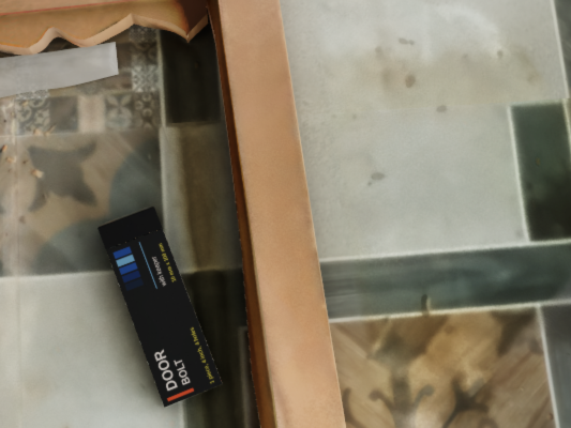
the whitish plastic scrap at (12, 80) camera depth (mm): 730
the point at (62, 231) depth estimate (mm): 716
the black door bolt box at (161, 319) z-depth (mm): 685
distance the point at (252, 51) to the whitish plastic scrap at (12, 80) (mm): 203
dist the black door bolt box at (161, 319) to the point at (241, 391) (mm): 87
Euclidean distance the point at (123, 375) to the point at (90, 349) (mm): 34
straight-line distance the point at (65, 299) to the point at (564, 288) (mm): 413
